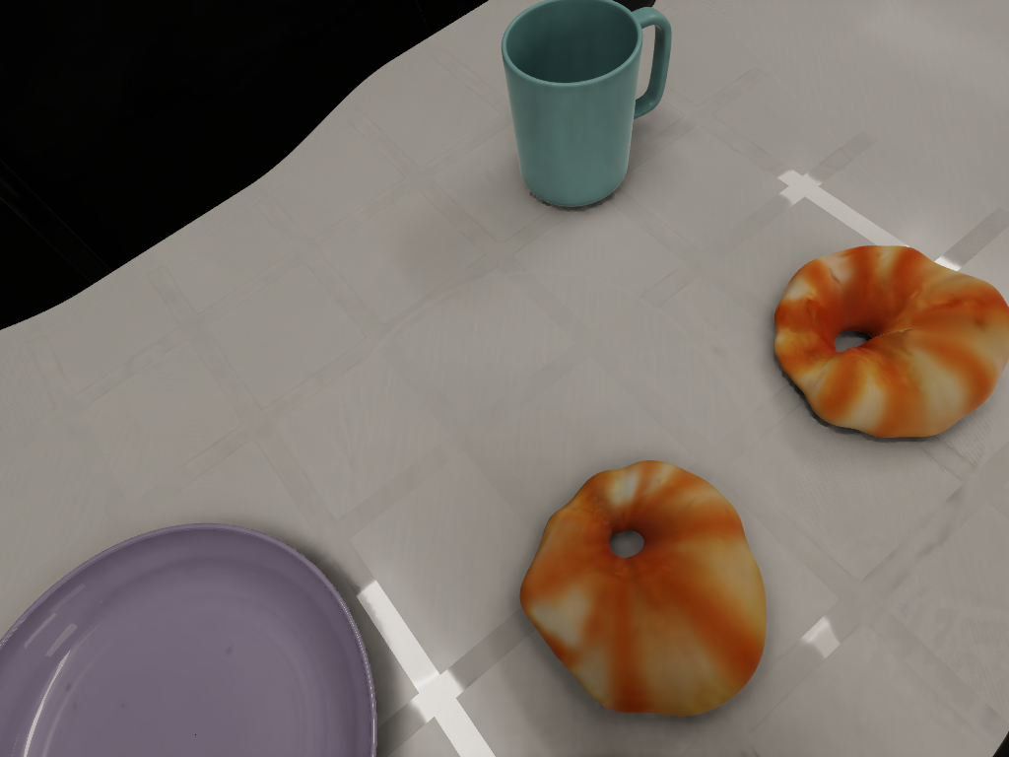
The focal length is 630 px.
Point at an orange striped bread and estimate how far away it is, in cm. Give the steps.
Position in the image: (877, 390)
Edge pixels: (891, 245), (891, 437)
Size in pixels = 437 − 245 = 192 px
Actual size ≈ 10.1 cm
Distance from the camera = focal length × actual size / size in pixels = 630 × 10.1 / 192 = 33.1 cm
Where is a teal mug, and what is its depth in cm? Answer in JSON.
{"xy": [563, 115], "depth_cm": 34.6}
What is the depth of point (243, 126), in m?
0.686
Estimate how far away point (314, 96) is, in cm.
71.8
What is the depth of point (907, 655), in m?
0.280
